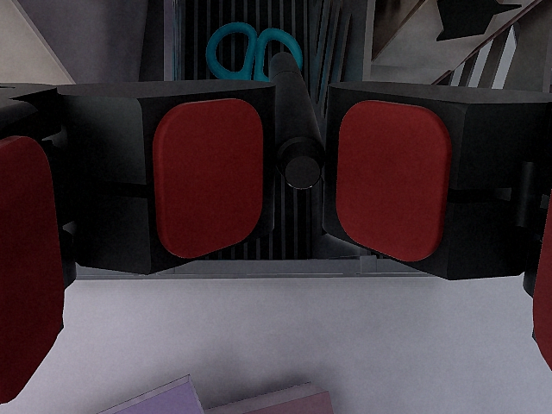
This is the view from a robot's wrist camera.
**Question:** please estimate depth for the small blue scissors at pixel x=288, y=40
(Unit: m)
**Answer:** 0.312 m.

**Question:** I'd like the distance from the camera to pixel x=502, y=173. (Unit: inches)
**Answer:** 4.5 in.

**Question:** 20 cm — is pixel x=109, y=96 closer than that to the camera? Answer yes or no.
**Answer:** Yes.

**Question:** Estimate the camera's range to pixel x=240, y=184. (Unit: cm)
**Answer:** 12.9 cm.

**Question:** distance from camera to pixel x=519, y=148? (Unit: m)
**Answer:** 0.112 m.

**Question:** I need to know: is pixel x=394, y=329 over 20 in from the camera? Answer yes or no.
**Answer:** No.

